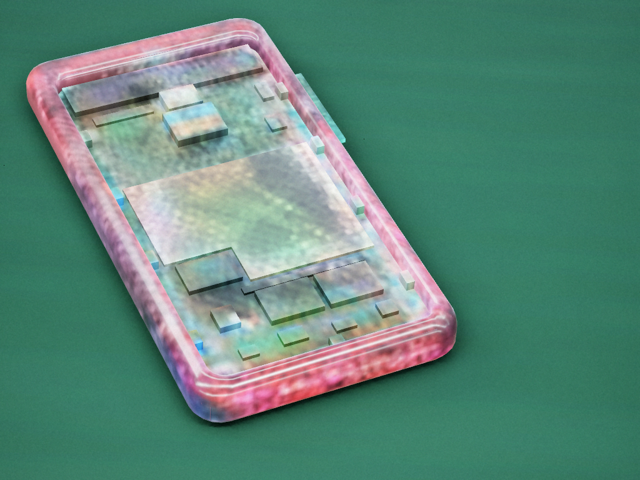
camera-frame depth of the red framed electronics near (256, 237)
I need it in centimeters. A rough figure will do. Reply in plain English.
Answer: In camera coordinates, the red framed electronics near (256, 237) have a depth of 47 centimeters.
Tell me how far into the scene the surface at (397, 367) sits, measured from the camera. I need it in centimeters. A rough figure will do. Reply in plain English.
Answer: The surface at (397, 367) lies at roughly 45 centimeters from the camera.
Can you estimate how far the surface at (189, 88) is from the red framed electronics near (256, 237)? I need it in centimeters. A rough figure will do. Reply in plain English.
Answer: Going straight from the red framed electronics near (256, 237) to the surface at (189, 88) covers 5 centimeters.
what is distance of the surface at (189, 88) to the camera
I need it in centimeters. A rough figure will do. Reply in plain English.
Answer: From the lens, the surface at (189, 88) is about 51 centimeters away.
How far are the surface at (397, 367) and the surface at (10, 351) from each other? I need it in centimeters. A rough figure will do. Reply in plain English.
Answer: The estimated distance from the surface at (10, 351) to the surface at (397, 367) is 9 centimeters.
